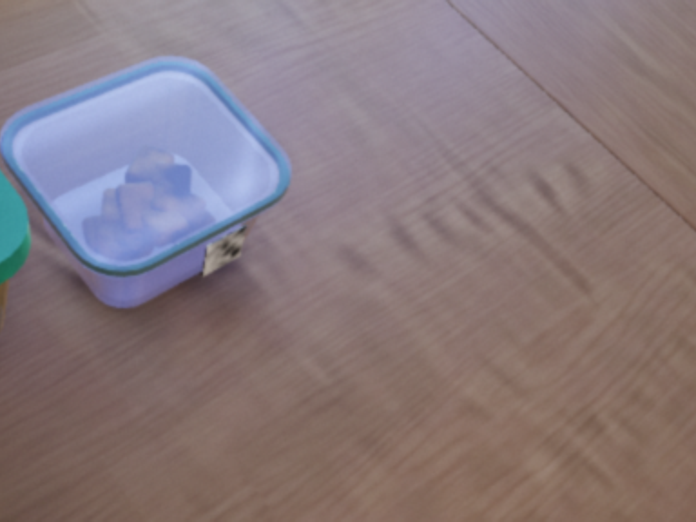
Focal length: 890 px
> Which is nearer in depth, the clear food container near <125, 162> or the spot at pixel <673, 330>?
The clear food container near <125, 162>.
> What's the 3D distance the clear food container near <125, 162> to the spot at pixel <403, 82>?
Around 24.5 centimetres.
> Which is at a greater distance from the camera, the spot at pixel <539, 396> or the spot at pixel <669, 227>?
The spot at pixel <669, 227>.
